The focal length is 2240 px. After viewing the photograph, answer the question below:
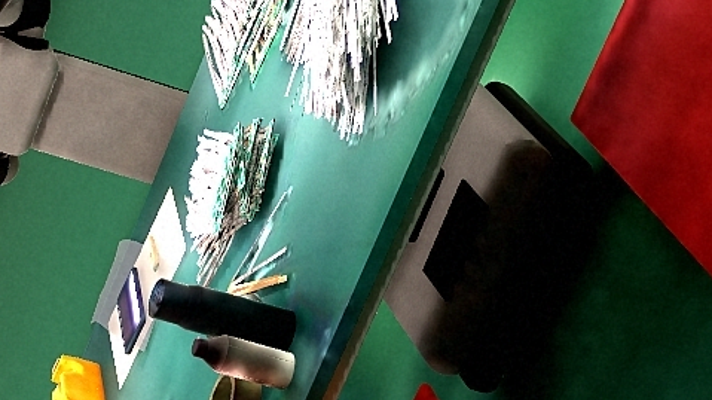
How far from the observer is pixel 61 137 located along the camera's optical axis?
4.00m

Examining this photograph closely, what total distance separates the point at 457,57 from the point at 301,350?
0.50m

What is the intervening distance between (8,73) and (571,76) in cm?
115.6

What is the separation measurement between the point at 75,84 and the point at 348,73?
0.94 metres

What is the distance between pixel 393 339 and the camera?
4858 mm

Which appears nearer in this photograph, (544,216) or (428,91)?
(428,91)

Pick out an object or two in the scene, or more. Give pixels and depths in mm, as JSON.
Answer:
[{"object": "black flask", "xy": [216, 320], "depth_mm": 3154}, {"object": "white rectangular sheet", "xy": [165, 229], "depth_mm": 3890}]

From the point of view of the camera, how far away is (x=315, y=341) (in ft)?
10.24

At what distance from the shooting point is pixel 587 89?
411.6 cm

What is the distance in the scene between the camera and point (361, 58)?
323.9 centimetres

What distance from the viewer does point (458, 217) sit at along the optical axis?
13.853ft

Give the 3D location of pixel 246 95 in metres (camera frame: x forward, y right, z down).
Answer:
(3.700, -0.181, -0.172)

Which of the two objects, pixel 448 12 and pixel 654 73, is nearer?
pixel 448 12

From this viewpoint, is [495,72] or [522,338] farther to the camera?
[495,72]

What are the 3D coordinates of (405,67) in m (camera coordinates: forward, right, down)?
(3.100, 0.068, -0.183)

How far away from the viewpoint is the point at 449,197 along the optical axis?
14.119 ft

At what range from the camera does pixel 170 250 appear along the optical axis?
383.4 cm

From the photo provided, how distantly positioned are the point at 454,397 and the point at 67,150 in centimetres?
99.4
